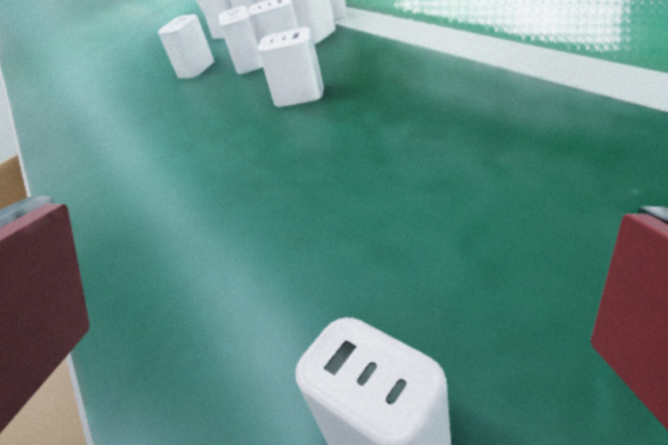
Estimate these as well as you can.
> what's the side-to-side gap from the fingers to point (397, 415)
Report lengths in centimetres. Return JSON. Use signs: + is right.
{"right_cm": 1.9}
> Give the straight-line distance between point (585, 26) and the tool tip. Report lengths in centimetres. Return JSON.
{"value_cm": 40.5}
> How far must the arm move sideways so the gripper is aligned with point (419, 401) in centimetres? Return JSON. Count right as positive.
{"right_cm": 2.5}
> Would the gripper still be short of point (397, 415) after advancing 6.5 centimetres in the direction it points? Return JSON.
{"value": false}
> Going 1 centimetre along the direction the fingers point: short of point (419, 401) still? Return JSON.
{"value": true}
